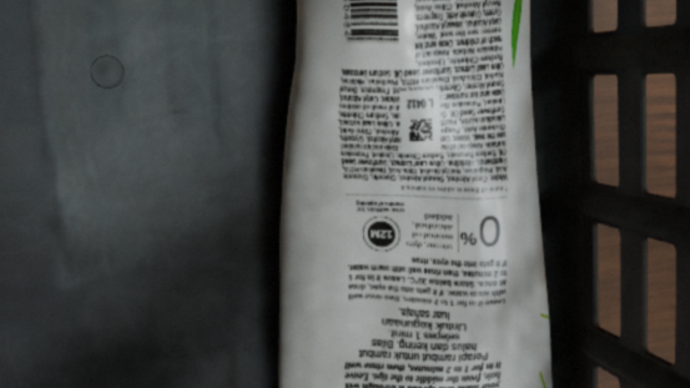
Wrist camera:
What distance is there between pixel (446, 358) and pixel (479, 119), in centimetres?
Around 5.9 centimeters.
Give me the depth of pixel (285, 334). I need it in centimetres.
The depth is 23.5 centimeters.
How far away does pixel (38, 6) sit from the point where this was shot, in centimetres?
Approximately 23.0 centimeters.
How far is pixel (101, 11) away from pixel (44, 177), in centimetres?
Around 4.3 centimeters.
